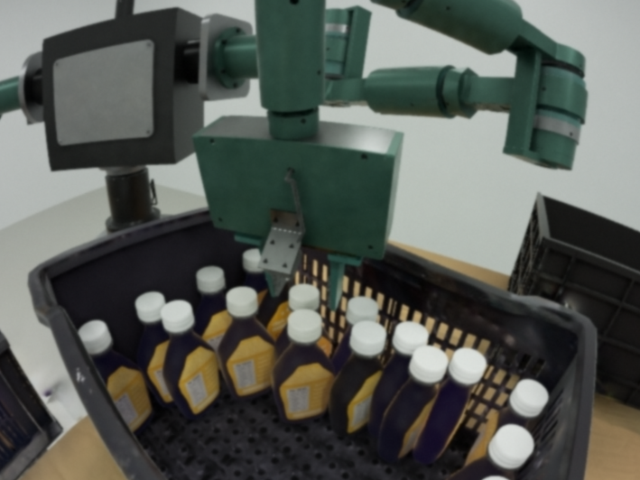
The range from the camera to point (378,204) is twenty-three centimetres.
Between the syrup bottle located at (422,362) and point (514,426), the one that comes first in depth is point (514,426).
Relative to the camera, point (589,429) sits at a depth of fifteen centimetres.
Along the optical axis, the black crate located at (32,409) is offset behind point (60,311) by eleven centimetres.
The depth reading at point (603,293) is forty centimetres.
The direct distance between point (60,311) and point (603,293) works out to sixty-eight centimetres.
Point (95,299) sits thirty-three centimetres from the camera.
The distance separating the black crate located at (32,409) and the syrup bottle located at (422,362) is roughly fifty-four centimetres.
